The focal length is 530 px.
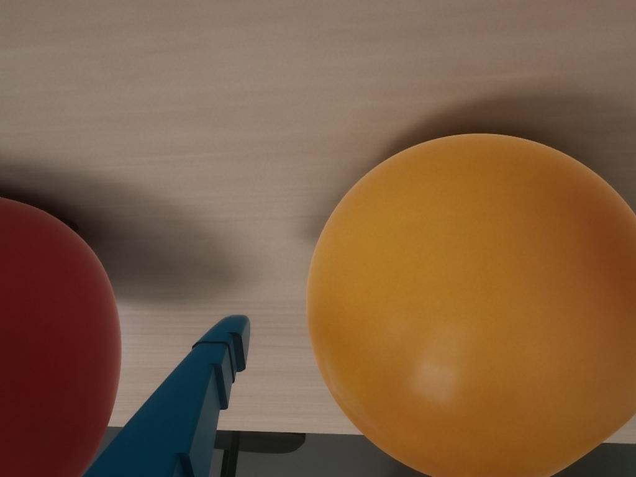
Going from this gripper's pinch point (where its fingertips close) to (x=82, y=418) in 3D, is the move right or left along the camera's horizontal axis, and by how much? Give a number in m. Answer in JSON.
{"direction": "left", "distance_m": 0.045}

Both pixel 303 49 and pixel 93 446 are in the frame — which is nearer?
pixel 303 49

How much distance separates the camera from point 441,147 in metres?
0.085

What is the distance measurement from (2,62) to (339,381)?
0.261 feet

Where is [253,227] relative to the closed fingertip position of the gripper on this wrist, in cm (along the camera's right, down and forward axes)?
(-1.2, -1.9, 1.8)

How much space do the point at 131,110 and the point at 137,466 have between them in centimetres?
6.3

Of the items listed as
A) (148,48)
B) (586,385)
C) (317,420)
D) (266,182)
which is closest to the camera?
(586,385)

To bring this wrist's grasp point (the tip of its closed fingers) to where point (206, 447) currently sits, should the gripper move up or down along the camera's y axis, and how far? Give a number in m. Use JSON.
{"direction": "down", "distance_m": 0.021}

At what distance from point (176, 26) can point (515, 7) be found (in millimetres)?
52

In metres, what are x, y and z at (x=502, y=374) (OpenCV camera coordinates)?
(0.023, 0.017, 0.068)

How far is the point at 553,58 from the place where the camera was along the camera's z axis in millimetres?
86

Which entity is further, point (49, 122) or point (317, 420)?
point (317, 420)

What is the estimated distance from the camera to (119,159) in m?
0.115

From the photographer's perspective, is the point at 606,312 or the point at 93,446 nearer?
the point at 606,312

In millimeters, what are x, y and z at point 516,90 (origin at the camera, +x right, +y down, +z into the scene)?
(34, -26, 92)

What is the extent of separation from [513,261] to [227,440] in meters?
1.997

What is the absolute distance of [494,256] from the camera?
0.226ft

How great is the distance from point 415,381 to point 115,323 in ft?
0.283

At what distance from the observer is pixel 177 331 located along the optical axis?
20.6 cm

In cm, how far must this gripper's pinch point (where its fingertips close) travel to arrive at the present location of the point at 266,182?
3.0

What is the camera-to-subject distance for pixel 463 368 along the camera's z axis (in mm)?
69

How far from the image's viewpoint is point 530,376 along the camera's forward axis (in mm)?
67

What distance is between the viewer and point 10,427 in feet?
0.322

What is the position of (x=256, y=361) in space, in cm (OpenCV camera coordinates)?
(-2.7, 5.3, 23.2)

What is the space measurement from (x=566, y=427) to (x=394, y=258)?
3.1 cm

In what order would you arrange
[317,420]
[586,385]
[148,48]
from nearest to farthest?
[586,385], [148,48], [317,420]

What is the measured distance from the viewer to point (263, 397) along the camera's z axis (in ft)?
0.938
